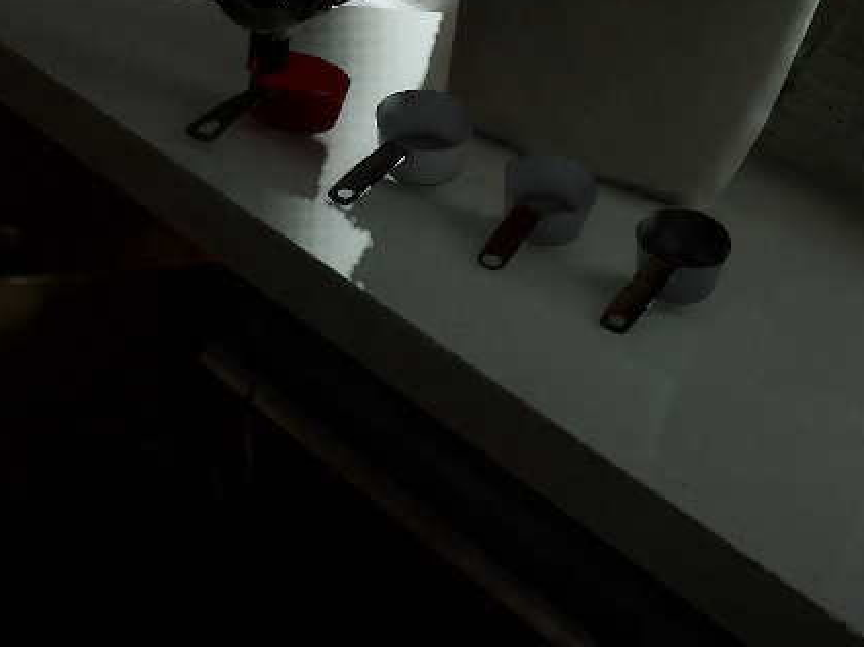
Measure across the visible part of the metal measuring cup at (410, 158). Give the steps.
Physical size ≈ 5.1 cm
Endpoints: (377, 139), (450, 182)
Apparent size = sqrt((450 - 377)^2 + (182 - 139)^2) = 85 px
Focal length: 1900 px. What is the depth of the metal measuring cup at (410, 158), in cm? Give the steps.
Depth = focal length * physical size / apparent size = 1900 * 5.1 / 85 = 114.0 cm
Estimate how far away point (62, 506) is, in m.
1.186
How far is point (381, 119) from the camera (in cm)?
116.9
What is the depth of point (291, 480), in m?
1.036
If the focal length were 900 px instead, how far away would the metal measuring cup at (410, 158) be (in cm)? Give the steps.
Depth = focal length * physical size / apparent size = 900 * 5.1 / 85 = 54.0 cm
